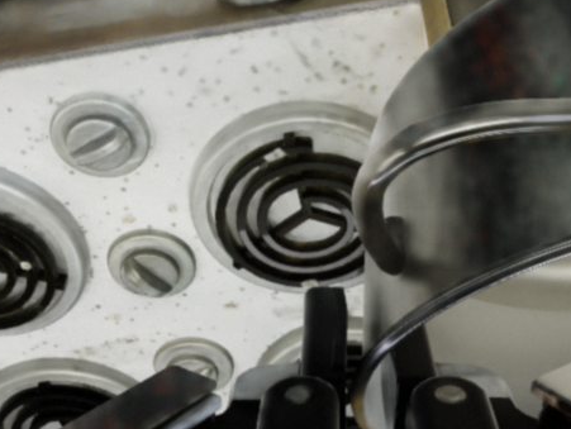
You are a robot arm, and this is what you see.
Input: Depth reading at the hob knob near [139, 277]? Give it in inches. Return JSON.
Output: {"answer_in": 21.5}
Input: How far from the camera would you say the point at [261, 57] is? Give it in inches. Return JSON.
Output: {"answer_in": 18.6}
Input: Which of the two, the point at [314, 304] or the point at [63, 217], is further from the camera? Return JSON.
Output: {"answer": "point at [63, 217]"}
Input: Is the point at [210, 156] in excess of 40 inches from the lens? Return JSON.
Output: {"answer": false}
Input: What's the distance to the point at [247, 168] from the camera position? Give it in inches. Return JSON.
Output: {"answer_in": 19.5}
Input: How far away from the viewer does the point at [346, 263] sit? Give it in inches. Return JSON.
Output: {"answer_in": 21.6}
